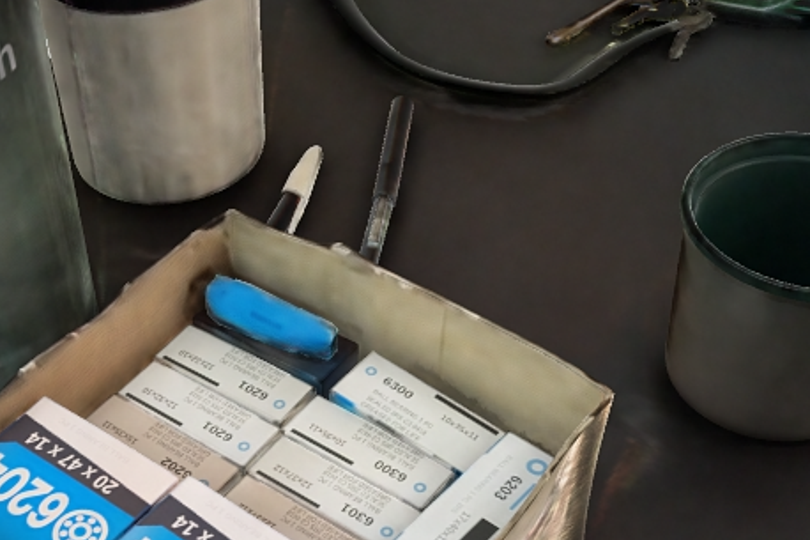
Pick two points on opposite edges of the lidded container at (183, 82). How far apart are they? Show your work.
Physical size ≈ 7.7 cm
Endpoints: (60, 100), (261, 72)
Size in pixels = √((261 − 60)² + (100 − 72)²) = 203 px
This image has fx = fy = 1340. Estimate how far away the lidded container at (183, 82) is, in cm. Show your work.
Distance from the camera = focal length × physical size ÷ size in pixels = 1340 × 7.7 ÷ 203 = 50.8 cm
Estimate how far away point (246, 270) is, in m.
0.415
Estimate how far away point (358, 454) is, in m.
0.373
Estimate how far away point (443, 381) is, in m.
0.389
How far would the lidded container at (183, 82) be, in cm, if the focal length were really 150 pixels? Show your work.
Distance from the camera = focal length × physical size ÷ size in pixels = 150 × 7.7 ÷ 203 = 5.7 cm
